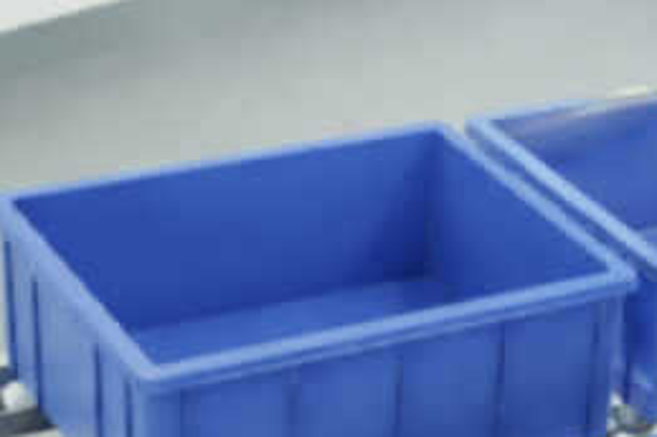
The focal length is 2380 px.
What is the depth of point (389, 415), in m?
2.007
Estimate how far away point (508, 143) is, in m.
2.299
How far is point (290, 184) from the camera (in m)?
2.258
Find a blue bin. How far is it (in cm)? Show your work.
Location: (158, 359)
Edge pixels: (17, 380), (636, 277)
Apparent size = √((636 - 17)² + (380 - 277)²) = 628 px
True size ≈ 55.3 cm
Depth = focal length × true size / apparent size = 2380 × 55.3 / 628 = 209.6 cm
